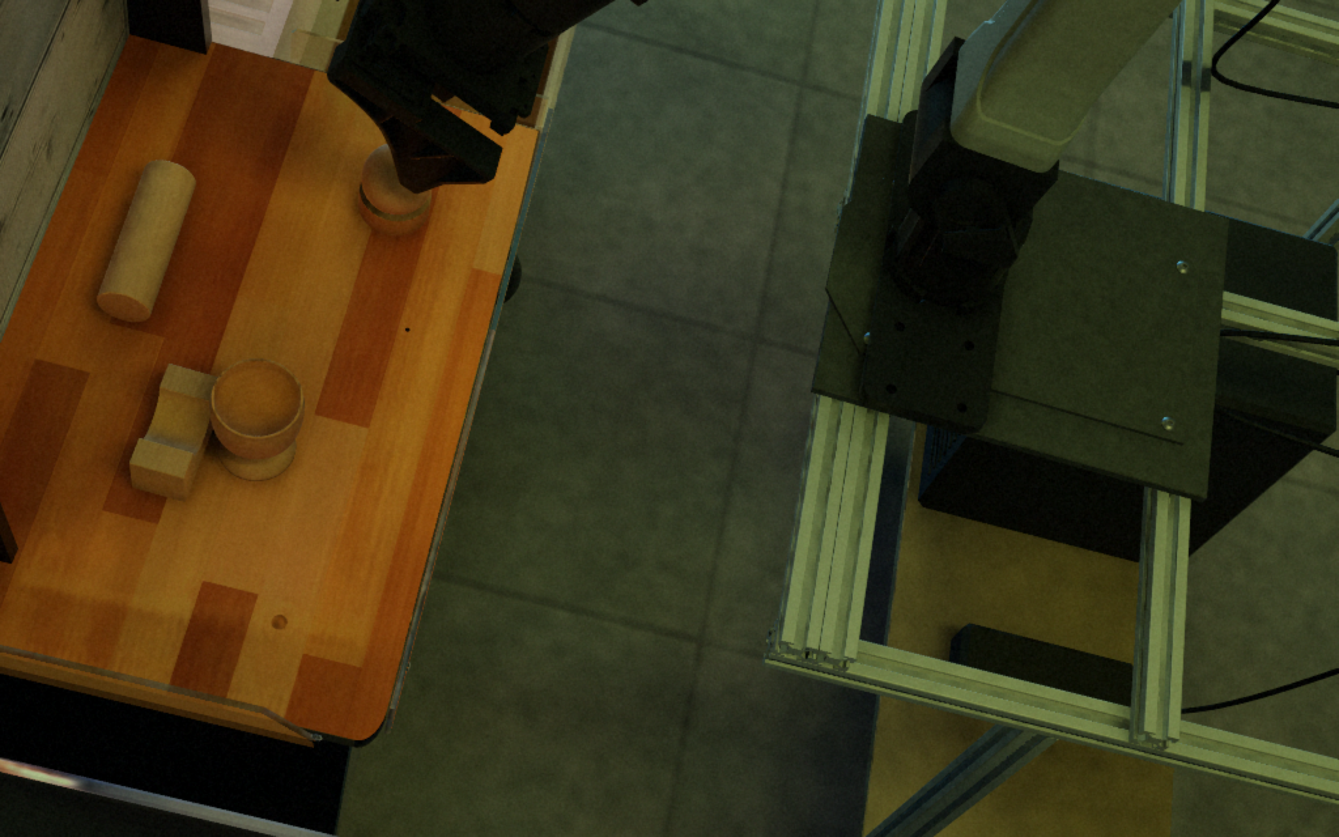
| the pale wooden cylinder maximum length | 0.093 m. |
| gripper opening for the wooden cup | 0.046 m. |
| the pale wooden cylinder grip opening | 0.029 m. |
